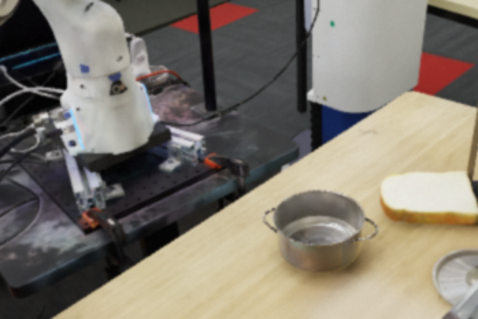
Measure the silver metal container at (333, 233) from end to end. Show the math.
Real span ≈ 12.6 cm
Opposite edges: (280, 255), (358, 203)
Apparent span = √((358 - 280)² + (255 - 203)²) = 94 px
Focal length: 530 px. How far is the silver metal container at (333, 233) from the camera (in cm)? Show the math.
Depth = focal length × real span / apparent span = 530 × 12.6 / 94 = 71.0 cm
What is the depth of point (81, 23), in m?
0.822
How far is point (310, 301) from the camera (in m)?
0.655
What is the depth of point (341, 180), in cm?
86.0
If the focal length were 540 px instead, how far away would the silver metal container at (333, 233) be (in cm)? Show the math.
Depth = focal length × real span / apparent span = 540 × 12.6 / 94 = 72.4 cm
